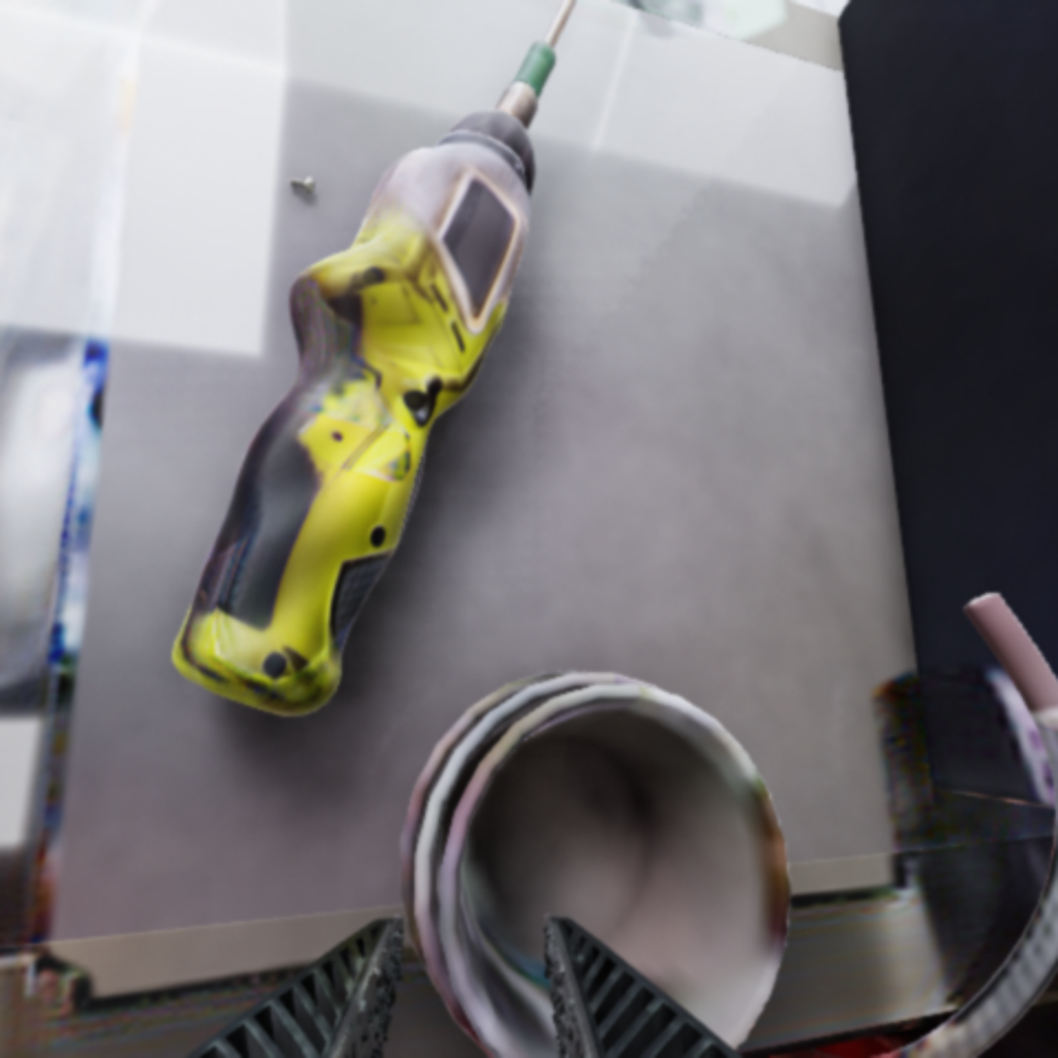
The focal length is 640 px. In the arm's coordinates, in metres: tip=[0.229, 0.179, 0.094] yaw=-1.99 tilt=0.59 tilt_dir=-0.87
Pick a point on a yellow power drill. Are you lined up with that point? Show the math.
Yellow power drill: pixel (402, 338)
Going straight down, the gripper lands at: (453, 900)
Gap right in the image ≈ -0.011 m
Gap up in the image ≈ 0.141 m
Image right, in the arm's axes = (cos(yaw), sin(yaw)) = (cos(-1.99), sin(-1.99)) = (-0.407, -0.913)
Image up, in the arm's axes = (-sin(yaw), cos(yaw)) = (0.913, -0.407)
Move = gap right × image right + gap up × image up = -0.011 × (-0.407, -0.913) + 0.141 × (0.913, -0.407) = (0.133, -0.047) m
Goal = tip + move = (0.229, 0.179) + (0.133, -0.047) = (0.362, 0.132) m
Length of the move = √(0.133² + (-0.047)²) = 0.141 m
Lined up (within 0.02 m)? 0.141 ≥ 0.02, so no
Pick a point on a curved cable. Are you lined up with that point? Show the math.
Curved cable: pixel (990, 616)
Going straight down, the gripper lands at: (453, 900)
Gap right in the image ≈ 0.163 m
Gap up in the image ≈ 0.062 m
Image right, in the arm's axes = (cos(yaw), sin(yaw)) = (cos(-1.99), sin(-1.99)) = (-0.407, -0.913)
Image up, in the arm's axes = (-sin(yaw), cos(yaw)) = (0.913, -0.407)
Move = gap right × image right + gap up × image up = 0.163 × (-0.407, -0.913) + 0.062 × (0.913, -0.407) = (-0.010, -0.174) m
Goal = tip + move = (0.229, 0.179) + (-0.010, -0.174) = (0.219, 0.005) m
Length of the move = √((-0.010)² + (-0.174)²) = 0.174 m
Lined up (within 0.02 m)? 0.174 ≥ 0.02, so no
